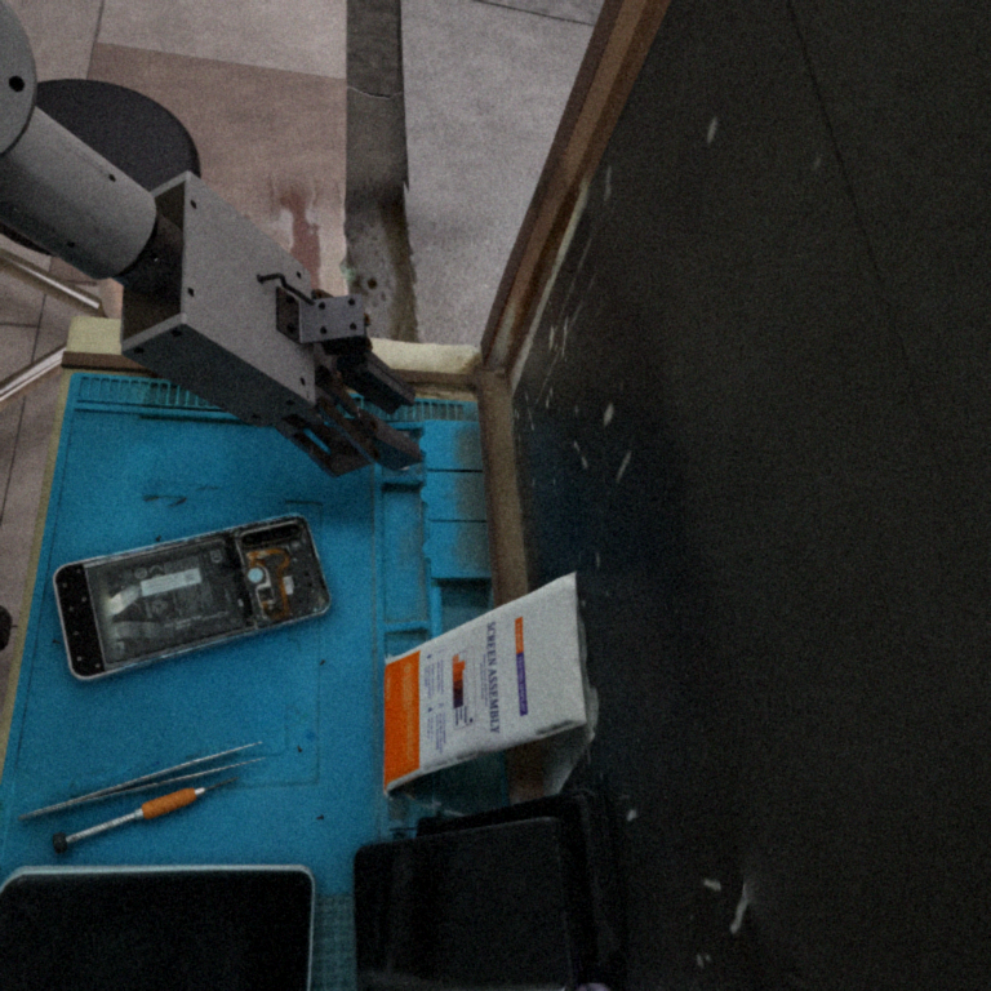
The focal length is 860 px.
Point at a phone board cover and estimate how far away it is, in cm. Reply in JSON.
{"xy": [302, 581], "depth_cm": 56.0}
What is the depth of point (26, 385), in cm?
143.0
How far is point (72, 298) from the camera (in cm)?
151.6
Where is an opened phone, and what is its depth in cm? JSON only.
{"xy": [100, 595], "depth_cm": 52.8}
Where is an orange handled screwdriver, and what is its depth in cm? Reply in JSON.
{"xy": [60, 843], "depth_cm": 46.2}
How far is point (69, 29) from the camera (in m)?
1.921
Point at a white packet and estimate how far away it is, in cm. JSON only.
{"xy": [466, 693], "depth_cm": 47.7}
